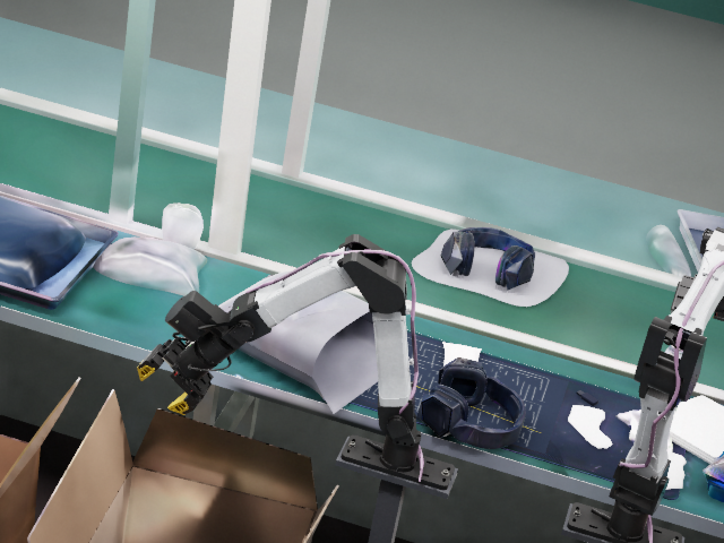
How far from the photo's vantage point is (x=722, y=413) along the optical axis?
3428 millimetres

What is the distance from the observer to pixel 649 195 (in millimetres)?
4235

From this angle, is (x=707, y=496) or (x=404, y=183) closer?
(x=707, y=496)

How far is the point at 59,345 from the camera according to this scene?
460.0 centimetres

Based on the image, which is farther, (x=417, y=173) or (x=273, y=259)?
(x=417, y=173)

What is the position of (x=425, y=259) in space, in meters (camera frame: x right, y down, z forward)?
(0.139, -0.026, 3.790)

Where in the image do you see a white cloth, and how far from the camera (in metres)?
(583,419), 3.353 metres

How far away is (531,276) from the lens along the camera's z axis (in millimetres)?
3742

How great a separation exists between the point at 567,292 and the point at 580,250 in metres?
0.17

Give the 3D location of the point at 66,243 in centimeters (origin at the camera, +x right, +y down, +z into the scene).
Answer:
(-60.0, -5.6, 352.3)

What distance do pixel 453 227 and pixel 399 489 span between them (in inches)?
37.48

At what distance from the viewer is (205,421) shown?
3.88 metres

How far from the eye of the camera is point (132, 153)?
142.24 inches

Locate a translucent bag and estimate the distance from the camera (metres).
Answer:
(673, 264), 3.904 metres

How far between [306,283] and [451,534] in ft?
4.74

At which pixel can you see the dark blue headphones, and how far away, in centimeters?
[456, 391], 322.5 centimeters

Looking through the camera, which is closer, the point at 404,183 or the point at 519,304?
the point at 519,304

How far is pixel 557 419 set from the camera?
3.35 meters

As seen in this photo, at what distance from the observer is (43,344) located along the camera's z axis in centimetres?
459.3

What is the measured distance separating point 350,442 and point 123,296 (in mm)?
628

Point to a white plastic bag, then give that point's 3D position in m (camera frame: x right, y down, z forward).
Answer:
(136, 267), at (-0.457, -0.008, 3.515)
